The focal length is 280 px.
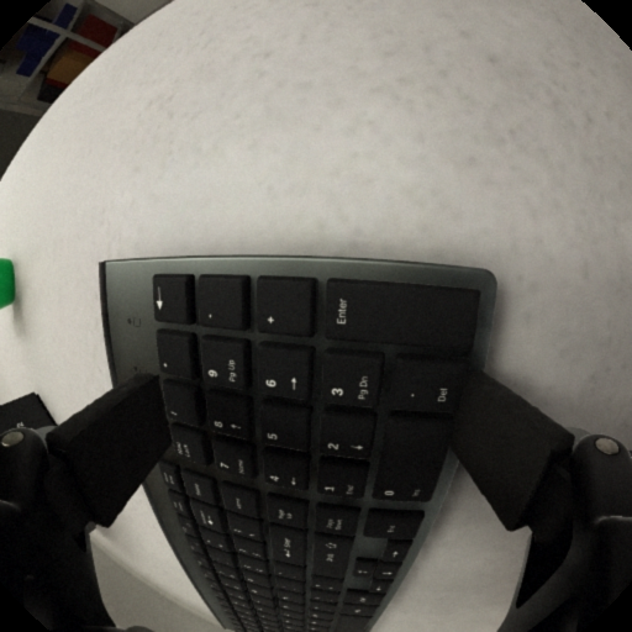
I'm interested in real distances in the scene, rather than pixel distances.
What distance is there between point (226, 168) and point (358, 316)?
0.070m

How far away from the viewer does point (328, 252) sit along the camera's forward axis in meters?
0.084

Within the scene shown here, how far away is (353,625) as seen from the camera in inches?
4.16

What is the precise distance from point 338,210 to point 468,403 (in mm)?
65

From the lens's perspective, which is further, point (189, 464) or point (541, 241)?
point (189, 464)

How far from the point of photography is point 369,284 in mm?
68

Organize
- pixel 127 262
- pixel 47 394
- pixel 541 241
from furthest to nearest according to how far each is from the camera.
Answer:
pixel 47 394 > pixel 127 262 > pixel 541 241

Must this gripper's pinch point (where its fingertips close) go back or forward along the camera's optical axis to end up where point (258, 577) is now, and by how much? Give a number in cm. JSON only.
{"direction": "forward", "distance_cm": 2.2}

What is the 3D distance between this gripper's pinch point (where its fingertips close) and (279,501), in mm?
45

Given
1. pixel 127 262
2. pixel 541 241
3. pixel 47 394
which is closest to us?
pixel 541 241

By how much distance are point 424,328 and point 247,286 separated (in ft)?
0.158

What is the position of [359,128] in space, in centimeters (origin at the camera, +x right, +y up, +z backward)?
(1.4, 5.8, -7.4)

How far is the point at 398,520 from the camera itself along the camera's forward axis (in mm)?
80

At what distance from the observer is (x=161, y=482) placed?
0.108 metres

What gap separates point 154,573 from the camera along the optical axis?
8.41 inches

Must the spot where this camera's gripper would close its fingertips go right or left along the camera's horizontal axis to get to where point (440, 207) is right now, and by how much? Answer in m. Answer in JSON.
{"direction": "right", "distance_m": 0.038}

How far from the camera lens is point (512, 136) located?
0.060 metres

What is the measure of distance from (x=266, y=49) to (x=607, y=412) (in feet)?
0.630

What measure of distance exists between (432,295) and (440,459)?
0.050 meters

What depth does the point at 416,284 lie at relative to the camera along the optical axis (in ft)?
0.220

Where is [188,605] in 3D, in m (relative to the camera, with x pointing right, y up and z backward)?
(-0.178, -0.404, -0.218)

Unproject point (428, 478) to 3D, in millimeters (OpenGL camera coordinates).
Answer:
(36, -51, -75)

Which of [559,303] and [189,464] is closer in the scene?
[559,303]

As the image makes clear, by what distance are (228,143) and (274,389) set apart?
3.40 inches

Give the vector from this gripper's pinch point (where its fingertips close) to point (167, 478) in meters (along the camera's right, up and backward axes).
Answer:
(-0.064, -0.047, -0.016)

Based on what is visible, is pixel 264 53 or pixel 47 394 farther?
pixel 47 394

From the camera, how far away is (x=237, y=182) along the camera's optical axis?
89mm
